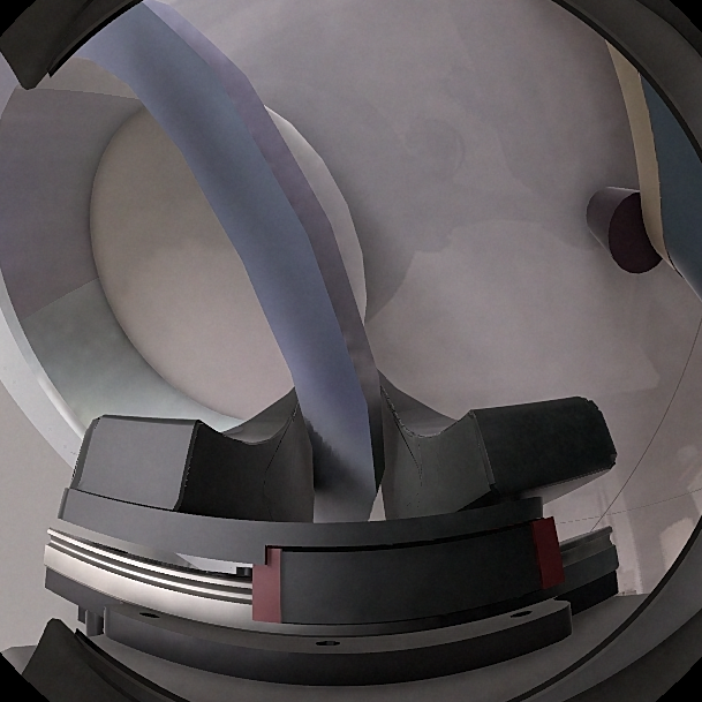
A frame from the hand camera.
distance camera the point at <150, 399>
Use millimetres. About 301 mm.
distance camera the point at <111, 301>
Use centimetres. I'd estimate 28.1 cm.
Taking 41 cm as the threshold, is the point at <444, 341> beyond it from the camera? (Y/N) N
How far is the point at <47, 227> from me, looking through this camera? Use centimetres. It's 18.6 cm away.
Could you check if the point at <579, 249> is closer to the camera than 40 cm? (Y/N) Y
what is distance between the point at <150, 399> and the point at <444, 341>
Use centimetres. It's about 30.1 cm.
